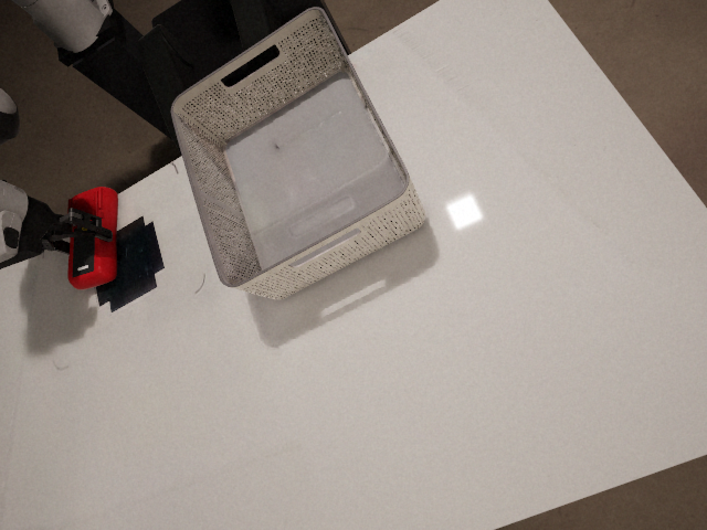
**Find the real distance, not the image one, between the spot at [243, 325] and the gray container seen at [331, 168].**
29.5 centimetres

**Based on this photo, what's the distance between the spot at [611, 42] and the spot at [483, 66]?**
100.5 centimetres

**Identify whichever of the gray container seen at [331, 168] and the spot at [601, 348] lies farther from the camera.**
the gray container seen at [331, 168]

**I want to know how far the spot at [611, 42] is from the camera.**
149.0 centimetres

